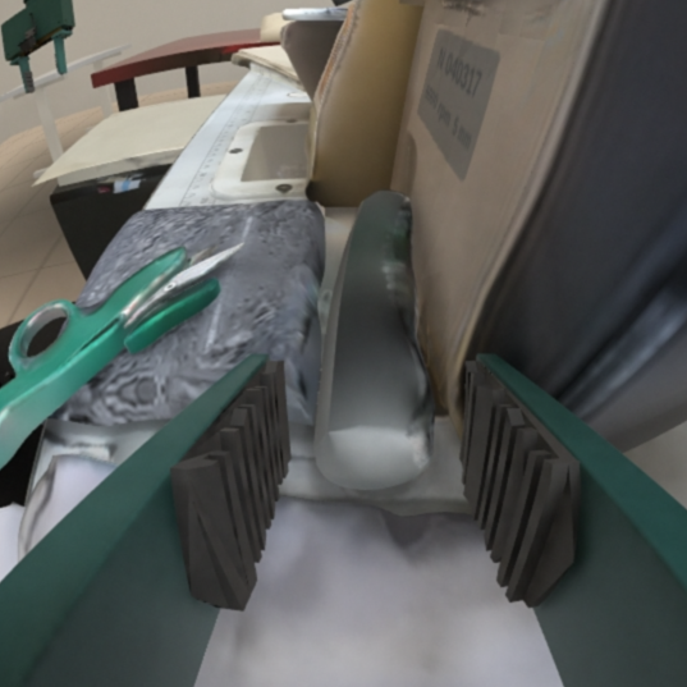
Q: Give the 3D distance separating the green thread snips at (132, 303) and the cream fabric panel at (147, 132).
A: Best guess: 74.0 centimetres.
Q: How much larger is the depth of the cream fabric panel at (147, 132) than that of the green thread snips at (132, 303)?
A: Around 51.8 centimetres deeper.
Q: Checking: how far is the surface at (321, 584) from my camera right now?
A: Close to 6.7 centimetres.
Q: Which sits further from the lens, the surface at (347, 96) or the surface at (522, 163)?
A: I'd go with the surface at (347, 96).
Q: Please report the distance between the lens and the surface at (141, 352).
A: 10.8 centimetres from the camera.
Q: Along the viewing direction, how far away is the surface at (252, 316)?
A: Estimated at 11.7 centimetres.
Q: The surface at (513, 344) — depth?
A: The depth is 7.0 centimetres.
